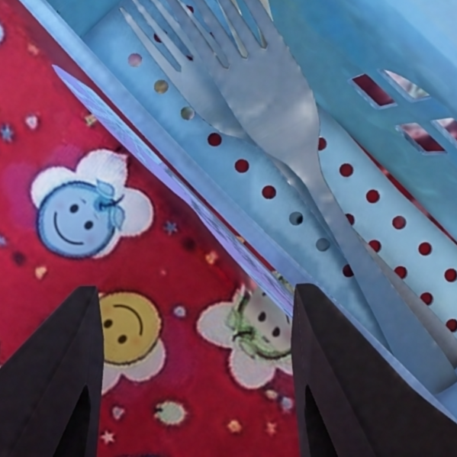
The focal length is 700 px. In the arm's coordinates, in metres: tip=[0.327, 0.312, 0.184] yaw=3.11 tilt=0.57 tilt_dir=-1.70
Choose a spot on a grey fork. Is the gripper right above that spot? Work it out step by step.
Grey fork: at (287, 106)
Where the gripper would land: (178, 235)
Error right in the image ≈ 0.032 m
Error up in the image ≈ 0.041 m
Image right, in the arm's axes = (cos(yaw), sin(yaw)) = (cos(3.11), sin(3.11)) = (-1.000, 0.032)
Image up, in the arm's axes = (-sin(yaw), cos(yaw)) = (-0.032, -1.000)
Move = error right × image right + error up × image up = 0.032 × (-1.000, 0.032) + 0.041 × (-0.032, -1.000) = (-0.033, -0.040) m
New position = tip + move = (0.327, 0.312) + (-0.033, -0.040) = (0.294, 0.272) m
Distance to move = √((-0.033)² + (-0.040)²) = 0.052 m
Lined up (within 0.02 m)? 0.052 ≥ 0.02, so no
